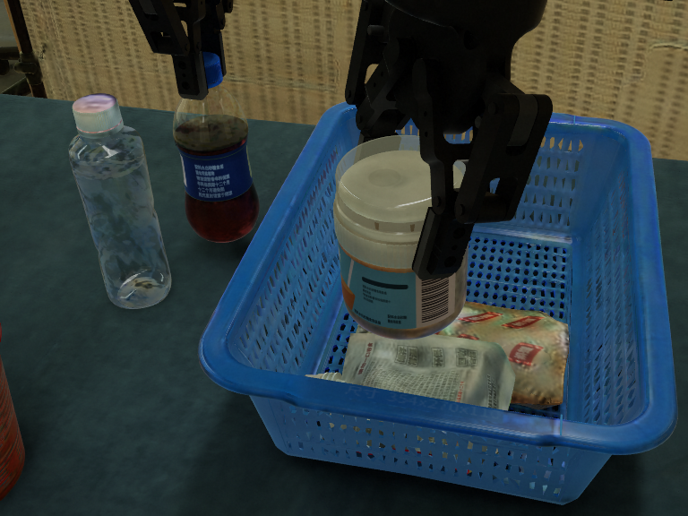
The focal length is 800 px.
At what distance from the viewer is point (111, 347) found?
623 millimetres

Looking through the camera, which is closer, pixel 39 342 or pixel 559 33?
pixel 39 342

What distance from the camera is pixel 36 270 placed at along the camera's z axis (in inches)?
27.69

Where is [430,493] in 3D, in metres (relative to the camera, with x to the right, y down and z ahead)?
(0.055, 0.149, 0.509)

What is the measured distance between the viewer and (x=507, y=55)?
1.105 feet

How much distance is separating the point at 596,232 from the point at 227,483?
357 millimetres

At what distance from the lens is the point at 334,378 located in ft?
1.804

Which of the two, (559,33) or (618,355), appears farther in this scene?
(559,33)

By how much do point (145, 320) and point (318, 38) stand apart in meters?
0.886

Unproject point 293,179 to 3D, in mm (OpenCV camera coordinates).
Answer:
(-38, -59, 607)

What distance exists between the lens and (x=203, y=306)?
0.657 meters

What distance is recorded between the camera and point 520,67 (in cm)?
125.0

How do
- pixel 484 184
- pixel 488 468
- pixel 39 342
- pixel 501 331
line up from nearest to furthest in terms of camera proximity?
pixel 484 184, pixel 488 468, pixel 501 331, pixel 39 342

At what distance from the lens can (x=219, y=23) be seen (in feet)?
1.990

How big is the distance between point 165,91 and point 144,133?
799 millimetres

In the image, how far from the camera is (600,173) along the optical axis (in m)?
0.668

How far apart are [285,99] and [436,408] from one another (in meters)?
1.172

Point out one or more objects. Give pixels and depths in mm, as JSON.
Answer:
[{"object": "blue basket", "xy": [641, 416], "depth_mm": 417}, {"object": "clear water bottle", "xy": [108, 203], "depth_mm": 588}, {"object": "dark cola bottle", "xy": [215, 202], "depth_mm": 657}]
